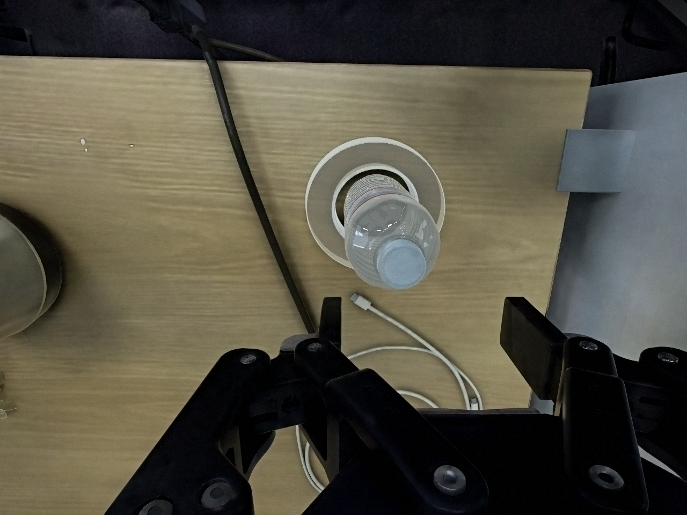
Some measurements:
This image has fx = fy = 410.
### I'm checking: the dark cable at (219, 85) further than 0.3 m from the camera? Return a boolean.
true

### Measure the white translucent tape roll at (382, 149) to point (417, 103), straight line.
0.060 m

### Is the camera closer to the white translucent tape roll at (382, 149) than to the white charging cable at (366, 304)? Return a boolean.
true

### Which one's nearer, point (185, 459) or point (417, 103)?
point (185, 459)

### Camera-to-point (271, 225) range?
0.418 m

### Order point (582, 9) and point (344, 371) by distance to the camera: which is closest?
point (344, 371)

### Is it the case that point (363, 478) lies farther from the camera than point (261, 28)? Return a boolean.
false

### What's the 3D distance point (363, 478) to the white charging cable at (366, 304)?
0.362 m

